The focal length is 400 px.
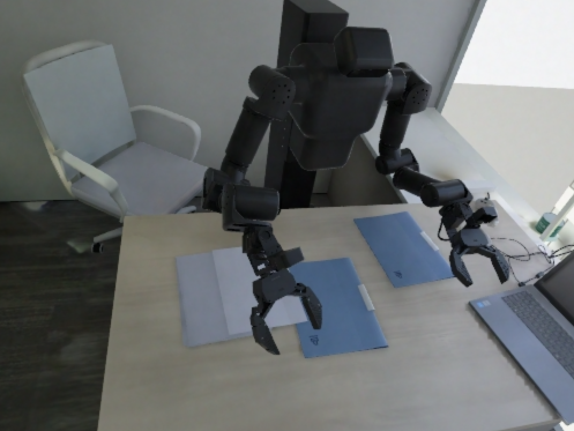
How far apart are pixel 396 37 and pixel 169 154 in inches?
52.65

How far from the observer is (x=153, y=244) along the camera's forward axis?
1.22m

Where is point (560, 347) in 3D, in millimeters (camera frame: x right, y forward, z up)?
(745, 1094, -358)

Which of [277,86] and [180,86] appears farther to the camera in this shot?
[180,86]

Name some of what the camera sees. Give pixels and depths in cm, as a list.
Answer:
- blue folder [410,254]: 131.4 cm

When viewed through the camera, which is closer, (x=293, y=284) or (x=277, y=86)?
(x=293, y=284)

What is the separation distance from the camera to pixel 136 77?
1988 mm

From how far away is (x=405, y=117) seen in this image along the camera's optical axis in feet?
4.32

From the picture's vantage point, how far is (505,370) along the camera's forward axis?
104.0cm

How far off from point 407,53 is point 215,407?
79.01 inches

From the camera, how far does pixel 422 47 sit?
2.18m

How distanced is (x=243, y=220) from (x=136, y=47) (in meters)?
1.45

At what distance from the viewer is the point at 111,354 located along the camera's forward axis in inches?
37.12

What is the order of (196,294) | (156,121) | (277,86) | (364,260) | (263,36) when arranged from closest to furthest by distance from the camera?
1. (277,86)
2. (196,294)
3. (364,260)
4. (263,36)
5. (156,121)

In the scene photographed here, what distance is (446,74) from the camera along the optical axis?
2.31 metres

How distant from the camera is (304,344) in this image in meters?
1.02

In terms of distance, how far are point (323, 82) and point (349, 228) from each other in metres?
0.52

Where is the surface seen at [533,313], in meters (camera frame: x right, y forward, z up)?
(0.716, 1.172, -0.286)
